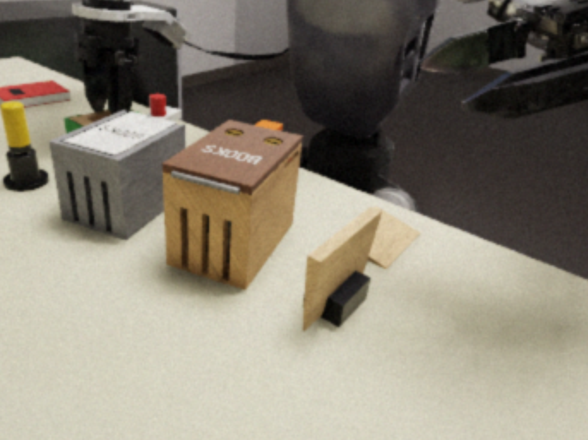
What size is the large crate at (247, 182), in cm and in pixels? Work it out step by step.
Actual size ≈ 15.0 cm
Edges: (217, 282), (236, 121)
Size in the image = √((236 − 217)² + (282 − 121)²) = 162 px
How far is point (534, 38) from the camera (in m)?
0.508
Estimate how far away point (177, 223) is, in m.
0.379
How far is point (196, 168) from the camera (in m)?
0.354
